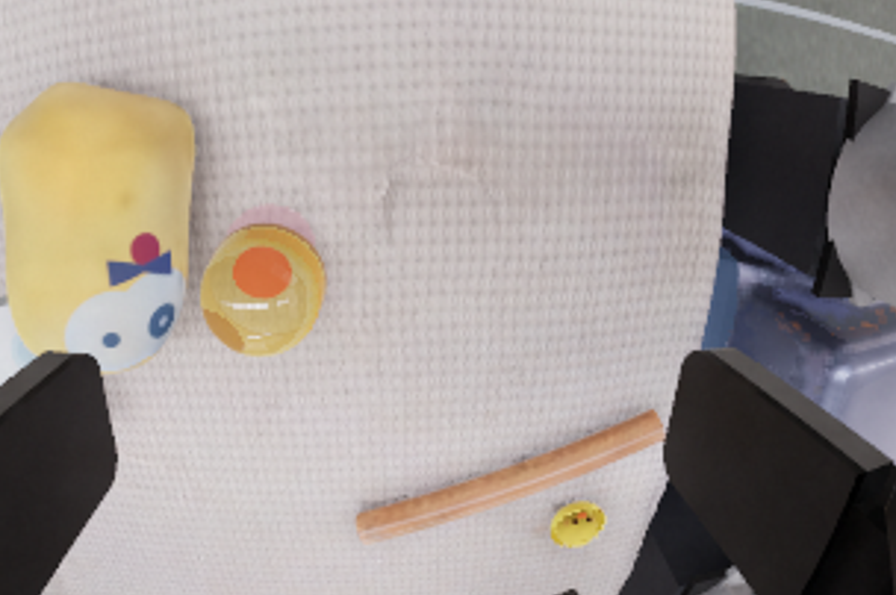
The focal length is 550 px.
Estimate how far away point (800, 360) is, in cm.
38.5
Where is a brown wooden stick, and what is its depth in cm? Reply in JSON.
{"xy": [428, 513], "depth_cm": 36.6}
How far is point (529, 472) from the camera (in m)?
0.360
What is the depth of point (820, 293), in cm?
33.2
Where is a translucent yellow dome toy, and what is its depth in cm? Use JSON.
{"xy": [266, 287], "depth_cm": 27.7}
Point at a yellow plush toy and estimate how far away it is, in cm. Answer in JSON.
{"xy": [134, 151], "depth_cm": 25.6}
